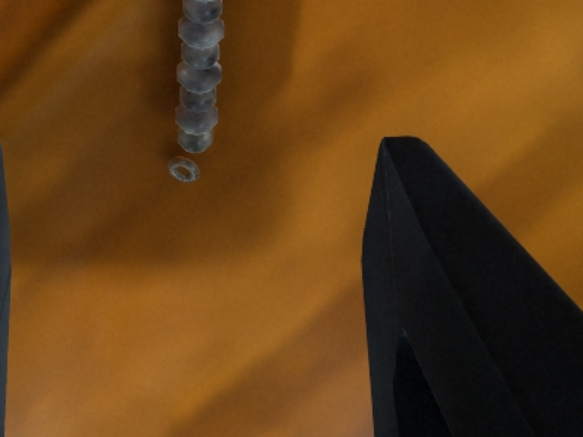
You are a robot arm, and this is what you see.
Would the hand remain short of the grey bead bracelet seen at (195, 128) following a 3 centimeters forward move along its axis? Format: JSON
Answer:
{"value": false}
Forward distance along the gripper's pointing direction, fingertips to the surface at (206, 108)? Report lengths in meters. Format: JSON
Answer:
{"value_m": 0.016}
